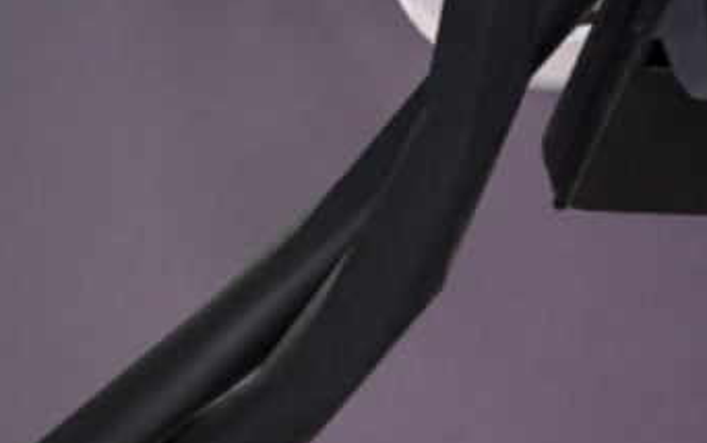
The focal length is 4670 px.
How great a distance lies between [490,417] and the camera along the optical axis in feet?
1.604

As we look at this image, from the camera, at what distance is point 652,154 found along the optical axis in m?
0.417

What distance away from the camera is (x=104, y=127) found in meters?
0.535

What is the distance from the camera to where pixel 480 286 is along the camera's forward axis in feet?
1.634

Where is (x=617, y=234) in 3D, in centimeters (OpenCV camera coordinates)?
(2.8, 0.1, 49.3)

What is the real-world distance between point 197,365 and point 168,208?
0.793 ft

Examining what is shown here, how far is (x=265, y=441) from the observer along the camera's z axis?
0.282 metres

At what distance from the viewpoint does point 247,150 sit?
523mm

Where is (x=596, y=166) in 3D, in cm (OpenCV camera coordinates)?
(2.2, -0.5, 41.8)

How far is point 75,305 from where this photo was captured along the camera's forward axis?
1.718 ft

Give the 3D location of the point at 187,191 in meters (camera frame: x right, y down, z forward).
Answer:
(-0.019, -0.003, 0.524)

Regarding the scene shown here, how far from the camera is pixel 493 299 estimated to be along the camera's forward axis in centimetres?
49.6

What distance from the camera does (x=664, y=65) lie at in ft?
1.362
